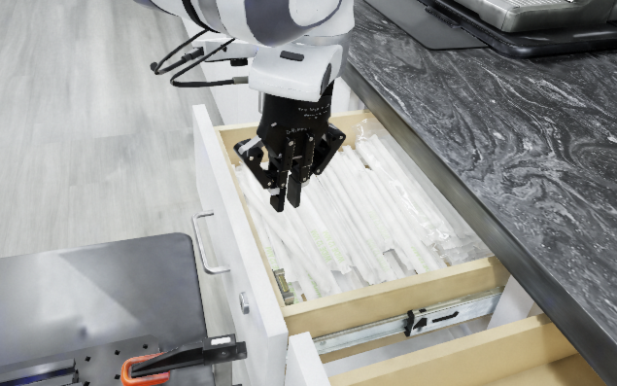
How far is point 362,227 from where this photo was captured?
67.1 centimetres

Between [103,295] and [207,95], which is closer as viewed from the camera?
[103,295]

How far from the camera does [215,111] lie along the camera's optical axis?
229.2cm

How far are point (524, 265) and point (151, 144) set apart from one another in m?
1.80

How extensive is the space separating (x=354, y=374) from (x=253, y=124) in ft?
1.36

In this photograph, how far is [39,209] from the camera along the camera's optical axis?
171.2 centimetres

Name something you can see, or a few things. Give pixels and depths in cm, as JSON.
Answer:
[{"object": "wrapped straw", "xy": [295, 250], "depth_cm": 61.7}, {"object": "dark grey mat", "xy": [421, 31], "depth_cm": 90.3}, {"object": "open wooden drawer", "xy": [267, 298], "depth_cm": 47.8}]

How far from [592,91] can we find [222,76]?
141.3 centimetres

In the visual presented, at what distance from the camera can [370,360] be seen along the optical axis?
934mm

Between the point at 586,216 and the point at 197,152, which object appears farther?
the point at 197,152

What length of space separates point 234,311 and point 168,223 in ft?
3.79

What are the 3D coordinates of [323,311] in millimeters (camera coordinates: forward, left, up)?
(506, -14, -115)

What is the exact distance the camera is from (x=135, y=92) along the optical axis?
236.6cm

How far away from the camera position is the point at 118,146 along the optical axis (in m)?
2.02

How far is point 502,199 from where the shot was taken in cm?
54.1

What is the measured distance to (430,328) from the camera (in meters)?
0.58

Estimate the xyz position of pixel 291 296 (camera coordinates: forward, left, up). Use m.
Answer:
(0.517, 0.017, -0.102)

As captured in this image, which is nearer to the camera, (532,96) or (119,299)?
(119,299)
